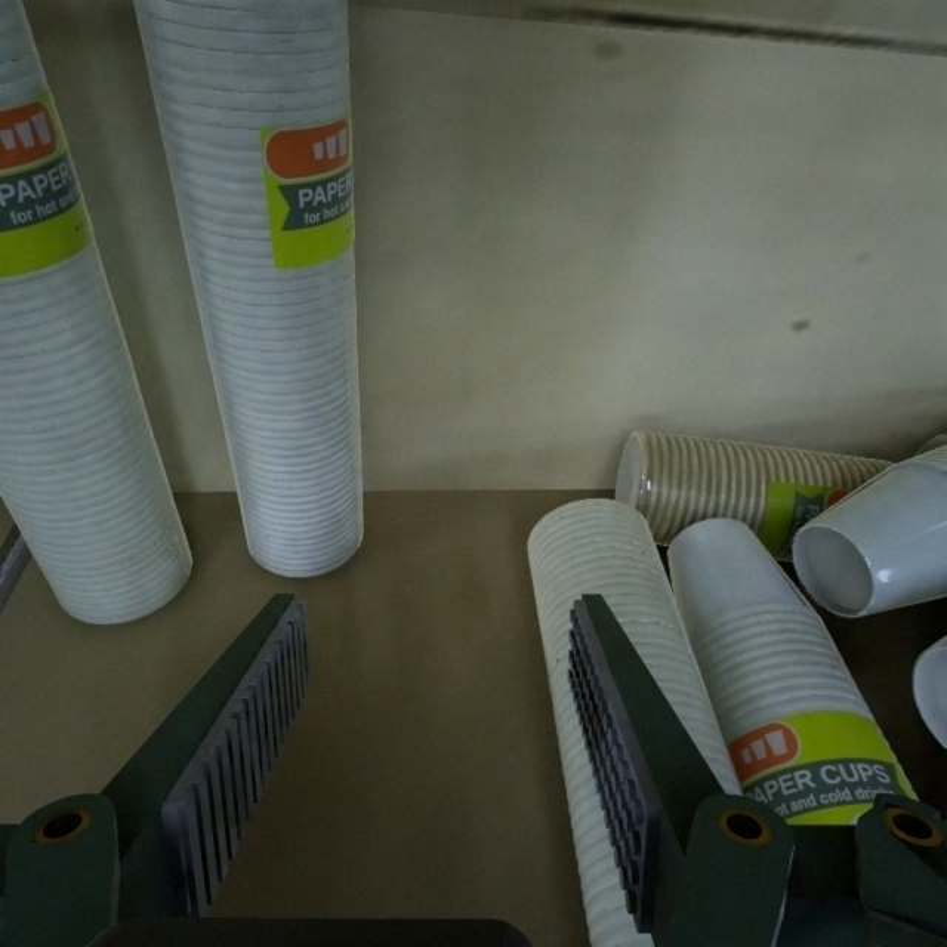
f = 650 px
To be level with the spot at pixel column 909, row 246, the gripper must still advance 14 cm.
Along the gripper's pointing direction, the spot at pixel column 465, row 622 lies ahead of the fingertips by 11 cm.
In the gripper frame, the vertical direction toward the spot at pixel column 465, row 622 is down.
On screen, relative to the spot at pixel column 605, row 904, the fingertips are higher.
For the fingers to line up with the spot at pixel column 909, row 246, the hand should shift 19 cm right.
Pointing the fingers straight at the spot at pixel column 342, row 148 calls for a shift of 3 cm left and 12 cm up.
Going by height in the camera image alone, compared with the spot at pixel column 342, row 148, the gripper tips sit lower.
